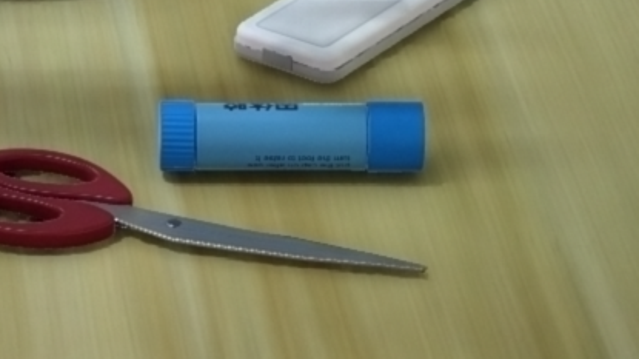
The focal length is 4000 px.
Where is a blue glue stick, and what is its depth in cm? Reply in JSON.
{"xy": [237, 131], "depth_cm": 147.3}
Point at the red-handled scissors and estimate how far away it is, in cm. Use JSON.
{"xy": [111, 201], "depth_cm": 145.1}
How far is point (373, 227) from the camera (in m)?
1.45
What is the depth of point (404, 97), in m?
1.54
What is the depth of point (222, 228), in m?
1.44
